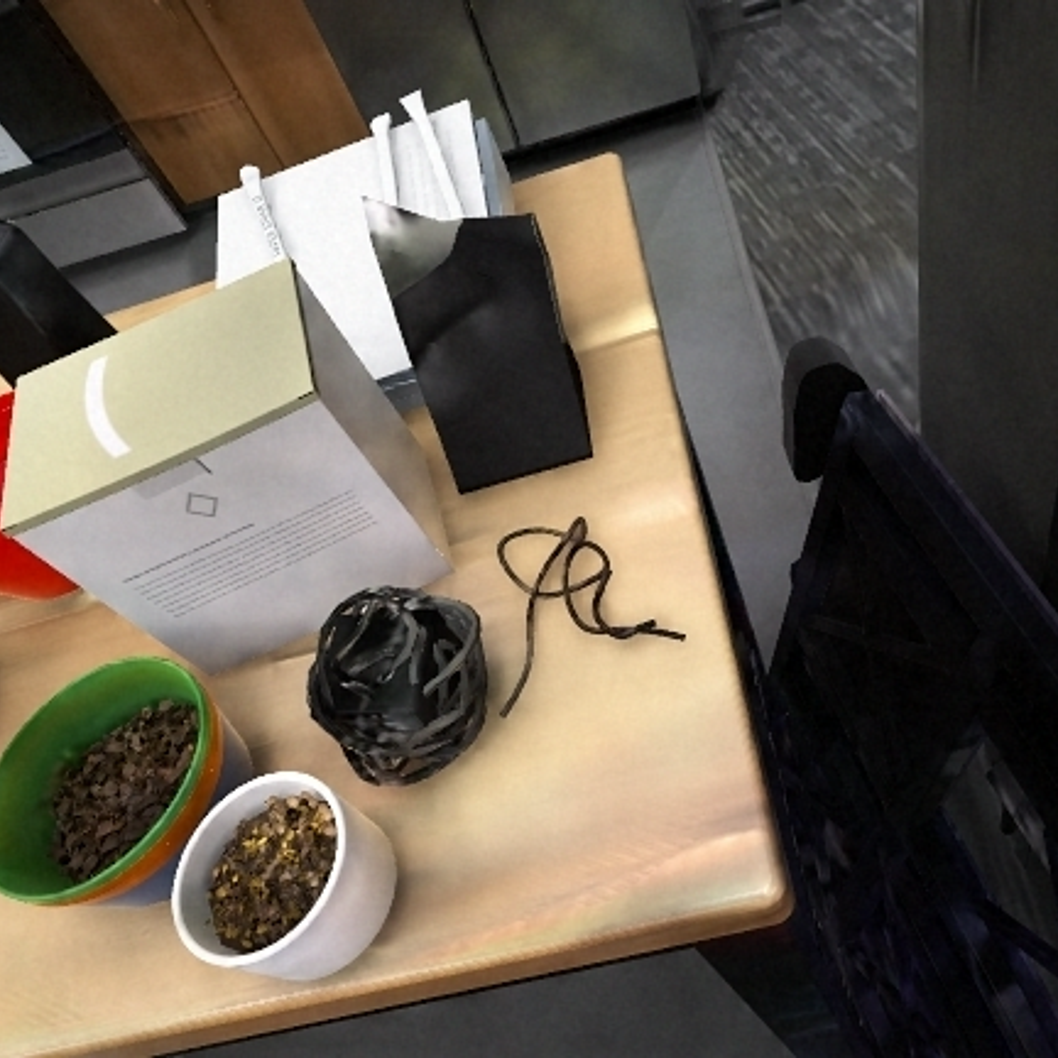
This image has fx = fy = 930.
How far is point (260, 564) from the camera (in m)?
0.486
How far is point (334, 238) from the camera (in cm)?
67.4
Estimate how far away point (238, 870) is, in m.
0.420
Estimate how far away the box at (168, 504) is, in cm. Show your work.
Real size ≈ 18.8 cm
Opposite edges: (45, 560), (391, 405)
Apparent size = sqrt((391 - 45)^2 + (560 - 405)^2) = 379 px
Depth = focal length * real size / apparent size = 930 * 18.8 / 379 = 46.1 cm
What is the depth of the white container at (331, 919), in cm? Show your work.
Real size ≈ 9.2 cm
Opposite edges: (193, 836), (379, 929)
Apparent size = sqrt((379 - 193)^2 + (929 - 836)^2) = 208 px
Depth = focal length * real size / apparent size = 930 * 9.2 / 208 = 41.1 cm
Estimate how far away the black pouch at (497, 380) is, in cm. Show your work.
Real size ≈ 15.9 cm
Opposite edges: (452, 220), (525, 476)
Apparent size = sqrt((525 - 452)^2 + (476 - 220)^2) = 266 px
Depth = focal length * real size / apparent size = 930 * 15.9 / 266 = 55.6 cm
